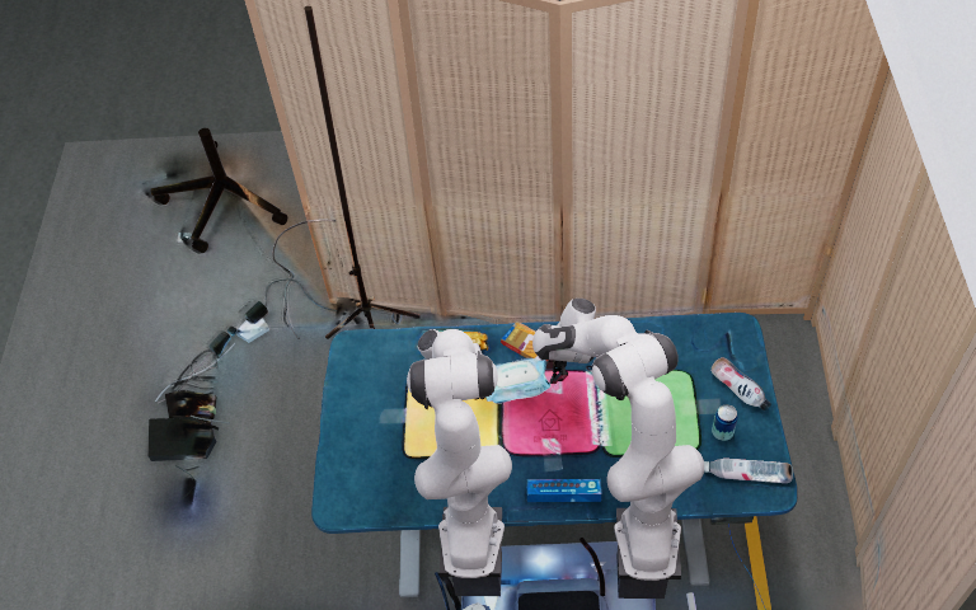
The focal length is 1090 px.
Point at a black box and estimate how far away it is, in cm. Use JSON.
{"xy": [189, 432], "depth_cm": 419.6}
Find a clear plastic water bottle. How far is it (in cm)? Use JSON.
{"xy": [726, 472], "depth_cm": 317.0}
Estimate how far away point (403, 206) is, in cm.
401.3
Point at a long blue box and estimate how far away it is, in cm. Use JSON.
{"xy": [590, 493], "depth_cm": 315.1}
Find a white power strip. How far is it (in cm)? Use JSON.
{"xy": [245, 332], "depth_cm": 448.1}
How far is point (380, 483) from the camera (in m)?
3.261
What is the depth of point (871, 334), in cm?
355.4
